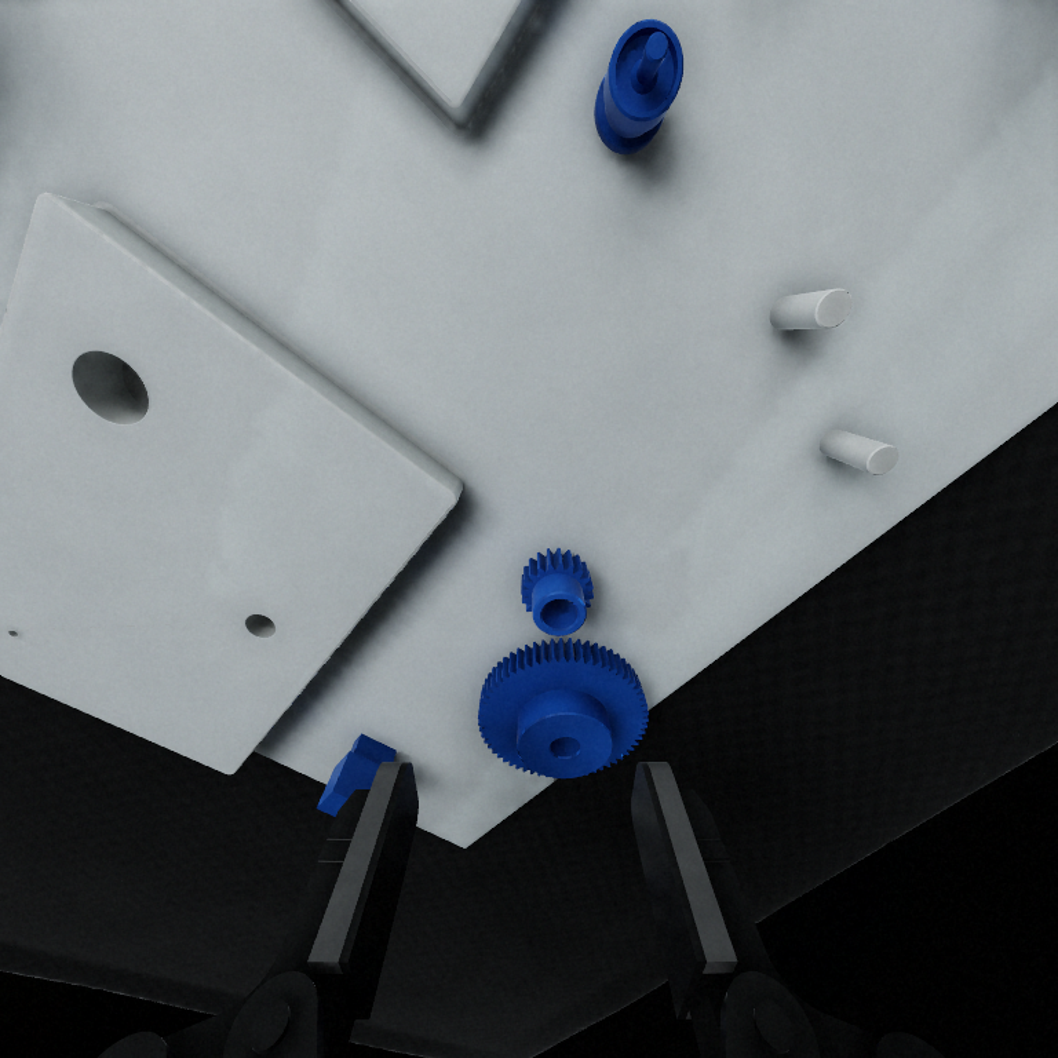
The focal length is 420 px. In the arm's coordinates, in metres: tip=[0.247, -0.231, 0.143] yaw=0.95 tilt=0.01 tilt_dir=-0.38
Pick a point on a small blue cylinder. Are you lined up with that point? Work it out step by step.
Small blue cylinder: at (659, 55)
Spot straight below the gripper: (525, 668)
Offset right in the picture: about 0.024 m
Offset up in the picture: about 0.146 m
Picture right, in the arm's axes = (cos(yaw), sin(yaw)) = (cos(0.95), sin(0.95)) = (0.582, 0.813)
Picture up, in the arm's axes = (-sin(yaw), cos(yaw)) = (-0.813, 0.582)
Move = offset right * picture right + offset up * picture up = 0.024 * (0.582, 0.813) + 0.146 * (-0.813, 0.582) = (-0.105, 0.104) m
New position = tip + move = (0.247, -0.231) + (-0.105, 0.104) = (0.142, -0.127) m
Length of the move = sqrt((-0.105)^2 + 0.104^2) = 0.148 m
Lined up (within 0.02 m)? 0.148 >= 0.02, so no
